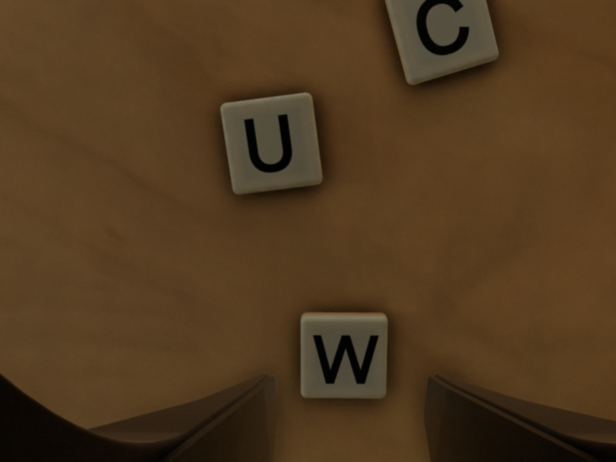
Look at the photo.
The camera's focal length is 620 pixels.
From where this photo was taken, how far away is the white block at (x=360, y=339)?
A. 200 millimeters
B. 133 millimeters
B.
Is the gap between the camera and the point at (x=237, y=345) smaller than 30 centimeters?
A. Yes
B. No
A.
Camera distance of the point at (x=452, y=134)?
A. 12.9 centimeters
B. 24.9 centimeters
A.
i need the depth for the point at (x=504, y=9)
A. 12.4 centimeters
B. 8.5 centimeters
A.
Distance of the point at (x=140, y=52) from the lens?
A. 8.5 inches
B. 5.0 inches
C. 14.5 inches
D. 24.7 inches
B.
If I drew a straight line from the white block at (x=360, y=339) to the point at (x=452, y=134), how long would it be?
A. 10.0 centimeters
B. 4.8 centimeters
B.
